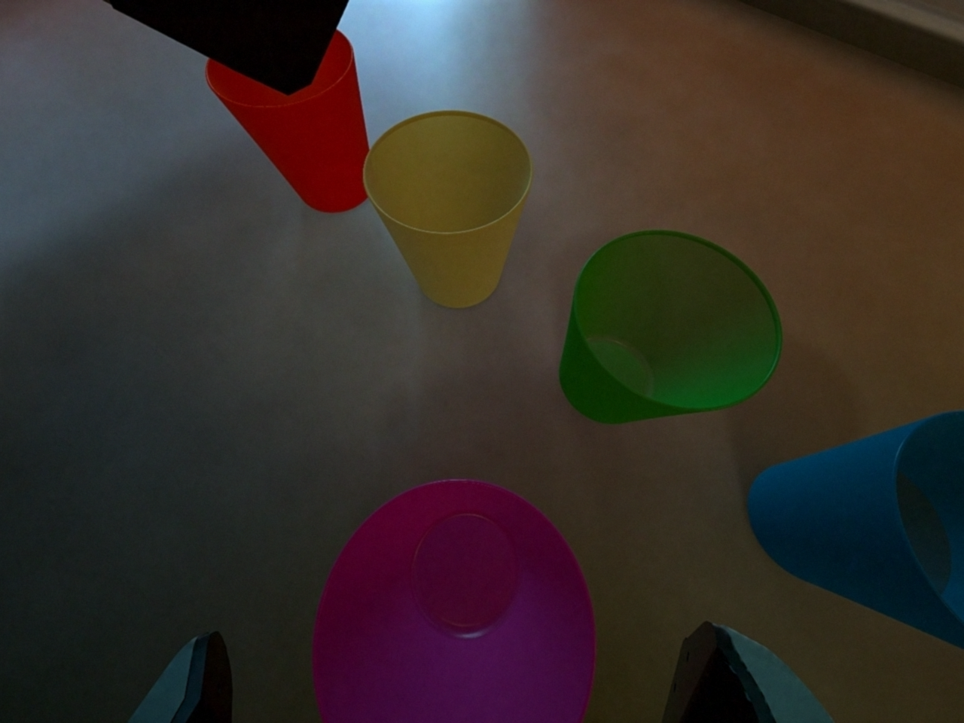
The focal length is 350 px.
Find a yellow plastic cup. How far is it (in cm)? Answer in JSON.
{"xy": [437, 167], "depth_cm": 20.0}
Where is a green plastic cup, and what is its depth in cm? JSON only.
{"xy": [624, 330], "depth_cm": 21.0}
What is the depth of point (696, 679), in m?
0.068
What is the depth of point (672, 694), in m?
0.083
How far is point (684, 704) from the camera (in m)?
0.072
